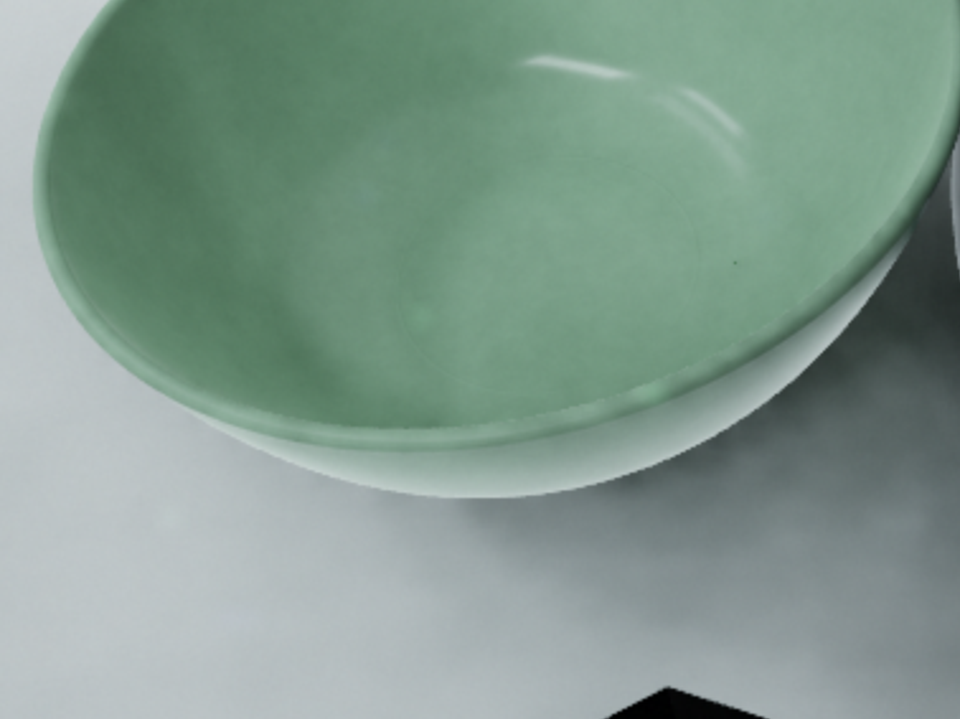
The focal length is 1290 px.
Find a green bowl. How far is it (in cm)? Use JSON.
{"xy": [392, 110], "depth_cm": 23.0}
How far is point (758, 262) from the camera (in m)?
0.202
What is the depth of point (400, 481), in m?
0.149
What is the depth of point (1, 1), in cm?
30.3
